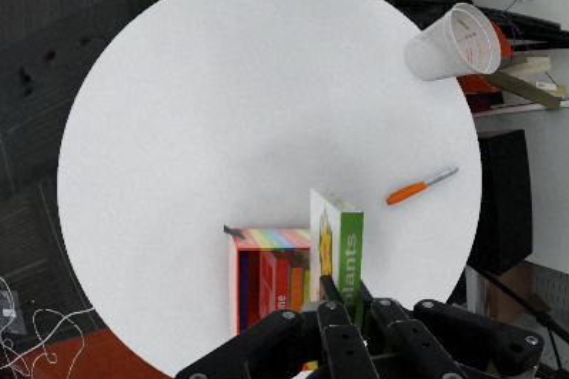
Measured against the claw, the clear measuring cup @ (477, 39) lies right.
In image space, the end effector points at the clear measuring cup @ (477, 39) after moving up.
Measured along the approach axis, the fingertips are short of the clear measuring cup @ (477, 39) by 179 mm.
